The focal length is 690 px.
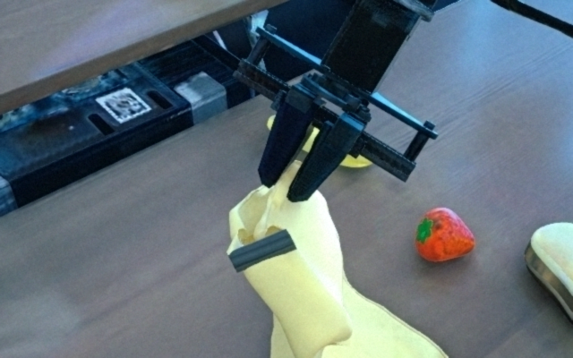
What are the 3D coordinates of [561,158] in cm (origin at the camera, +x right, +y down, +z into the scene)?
(23.7, -1.7, 59.0)

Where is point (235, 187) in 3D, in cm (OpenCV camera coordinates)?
(-4.2, 0.7, 56.8)

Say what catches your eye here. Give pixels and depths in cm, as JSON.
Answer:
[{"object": "red strawberry", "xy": [435, 232], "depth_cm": 48.4}]

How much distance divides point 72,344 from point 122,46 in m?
0.23

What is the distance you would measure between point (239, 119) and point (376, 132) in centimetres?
12.7

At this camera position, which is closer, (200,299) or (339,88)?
(339,88)

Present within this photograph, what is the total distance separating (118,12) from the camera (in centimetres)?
58.1

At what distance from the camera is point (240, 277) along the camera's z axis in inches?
19.57

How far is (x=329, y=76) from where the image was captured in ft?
1.06

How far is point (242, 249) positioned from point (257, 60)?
9.9 cm

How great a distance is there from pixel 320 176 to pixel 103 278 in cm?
23.7

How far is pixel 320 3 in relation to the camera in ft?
2.80

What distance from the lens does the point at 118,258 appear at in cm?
51.2

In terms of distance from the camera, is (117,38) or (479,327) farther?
(117,38)

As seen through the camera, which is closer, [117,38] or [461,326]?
[461,326]

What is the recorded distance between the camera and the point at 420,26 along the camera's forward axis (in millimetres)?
756

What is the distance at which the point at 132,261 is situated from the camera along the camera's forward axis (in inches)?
20.06

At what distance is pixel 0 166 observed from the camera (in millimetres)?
552
